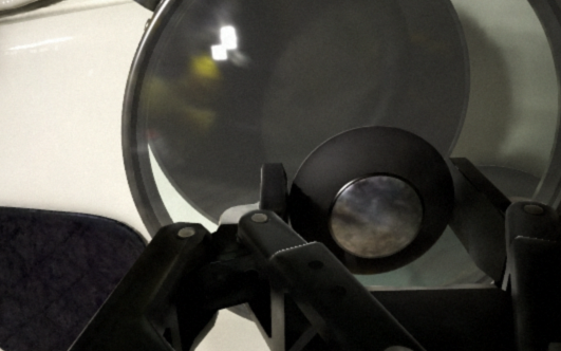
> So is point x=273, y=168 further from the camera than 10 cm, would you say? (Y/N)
Y
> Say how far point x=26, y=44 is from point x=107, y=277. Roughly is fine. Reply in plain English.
About 21 cm, straight-line.
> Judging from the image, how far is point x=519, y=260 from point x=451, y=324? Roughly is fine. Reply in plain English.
They're about 2 cm apart.
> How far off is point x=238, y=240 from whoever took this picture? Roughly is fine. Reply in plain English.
It's roughly 12 cm from the lens.
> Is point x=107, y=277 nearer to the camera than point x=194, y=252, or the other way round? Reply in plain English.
Point x=194, y=252 is closest.
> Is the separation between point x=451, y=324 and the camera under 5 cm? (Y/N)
N
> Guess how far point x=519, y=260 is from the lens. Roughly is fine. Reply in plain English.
10 cm.
